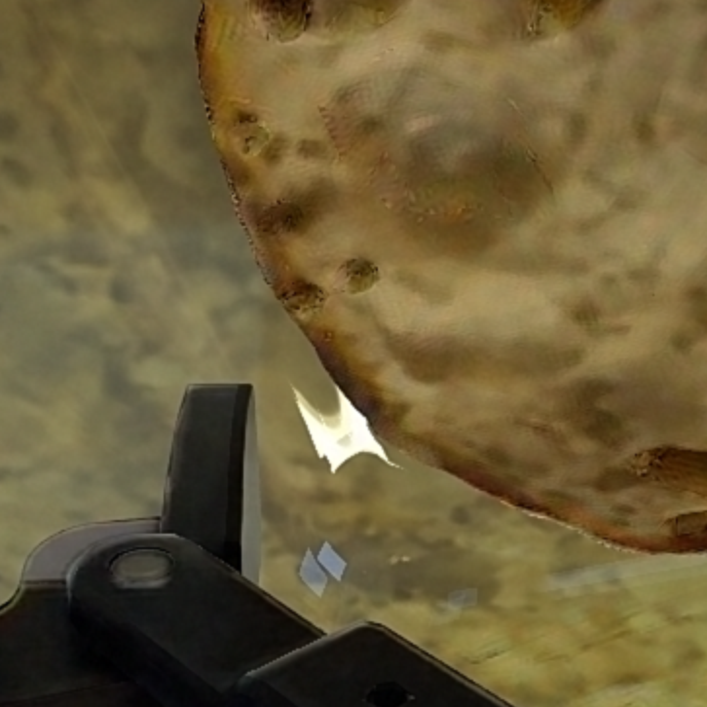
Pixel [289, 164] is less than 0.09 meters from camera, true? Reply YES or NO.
NO
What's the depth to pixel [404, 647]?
Roughly 0.094 meters
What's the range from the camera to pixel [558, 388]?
Roughly 0.172 meters
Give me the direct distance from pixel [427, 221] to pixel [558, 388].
Roughly 0.029 meters
